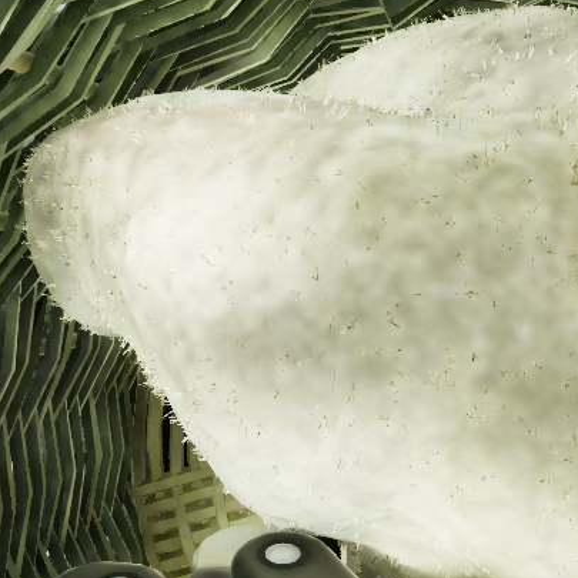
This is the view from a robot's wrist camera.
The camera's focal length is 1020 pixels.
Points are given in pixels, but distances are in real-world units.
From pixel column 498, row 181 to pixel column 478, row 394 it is 2cm.
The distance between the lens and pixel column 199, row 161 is 12cm.
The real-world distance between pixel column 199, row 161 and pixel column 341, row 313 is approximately 3cm.
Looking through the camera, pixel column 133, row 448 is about 24cm away.
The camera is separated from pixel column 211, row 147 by 12cm.
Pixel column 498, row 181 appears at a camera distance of 10cm.
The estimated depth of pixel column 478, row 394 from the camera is 10cm.
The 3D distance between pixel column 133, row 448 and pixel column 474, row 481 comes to 14cm.
